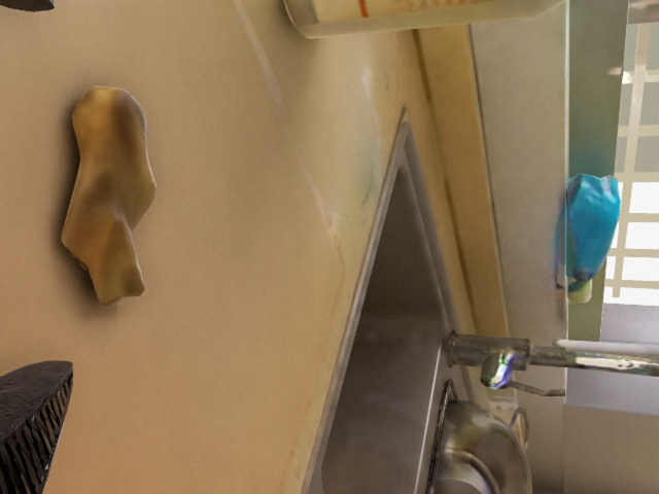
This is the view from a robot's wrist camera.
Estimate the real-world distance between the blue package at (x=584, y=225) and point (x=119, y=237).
27.5 inches.

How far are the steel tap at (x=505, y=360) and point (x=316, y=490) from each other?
17.0 inches.

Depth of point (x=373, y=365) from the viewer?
33.8 inches.

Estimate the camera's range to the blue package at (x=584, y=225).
31.5 inches.

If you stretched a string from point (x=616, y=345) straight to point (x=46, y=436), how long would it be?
30.5 inches.

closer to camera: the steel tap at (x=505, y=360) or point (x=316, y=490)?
Point (x=316, y=490).

